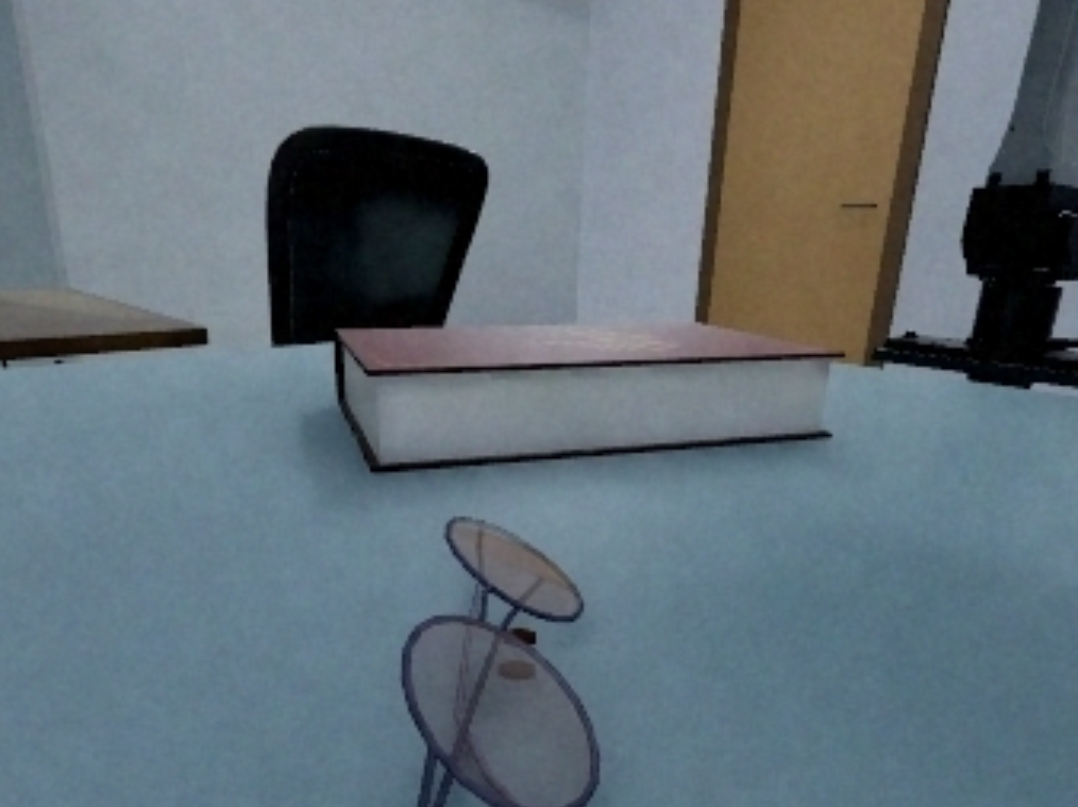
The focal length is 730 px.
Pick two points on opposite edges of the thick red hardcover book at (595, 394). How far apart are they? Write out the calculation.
Physical size ≈ 29.6 cm
Opposite edges: (338, 401), (825, 389)
Size in pixels = √((825 - 338)² + (401 - 389)²) = 487 px
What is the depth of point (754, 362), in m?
0.408
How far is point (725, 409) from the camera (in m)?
0.412
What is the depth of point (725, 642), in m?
0.212
